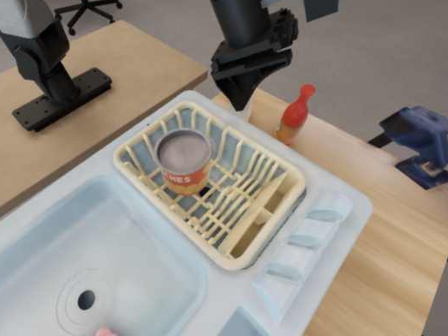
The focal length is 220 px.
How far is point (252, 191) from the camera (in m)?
0.29
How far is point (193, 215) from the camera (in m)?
0.27
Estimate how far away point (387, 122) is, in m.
0.33
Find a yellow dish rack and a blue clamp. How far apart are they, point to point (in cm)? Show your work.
Yellow dish rack: at (241, 240), depth: about 23.6 cm
Blue clamp: at (403, 127), depth: about 31.1 cm
Offset across the image: about 27.8 cm
Depth offset = 31.1 - 23.6 = 7.5 cm
Straight-line distance = sqrt(offset across the image^2 + depth offset^2) = sqrt(27.8^2 + 7.5^2) = 28.8 cm
